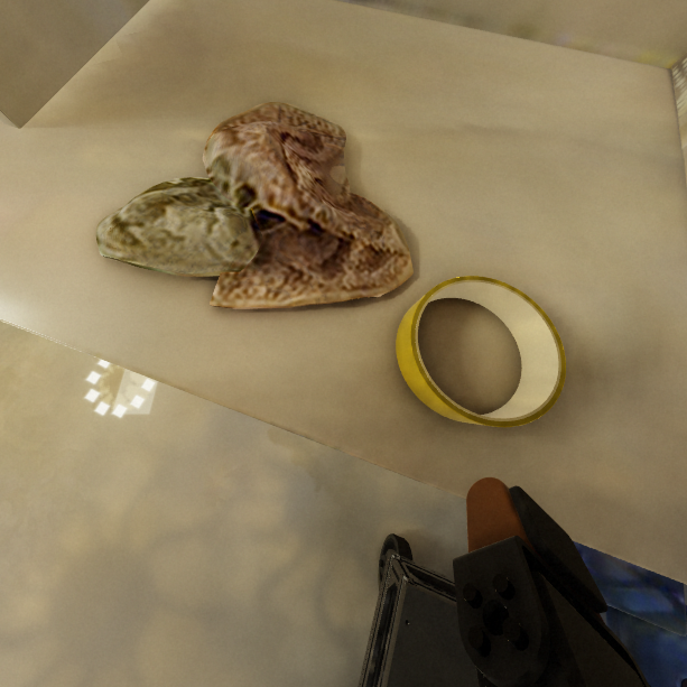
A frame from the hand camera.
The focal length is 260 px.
the pink brown cloth at (326, 262) distance from lens (inches)	6.1
nearer to lens (the spot at (555, 529) / the green cloth at (175, 220))	spot at (555, 529)
further back: the spot at (508, 322) or the yellow tape roll at (545, 393)	spot at (508, 322)
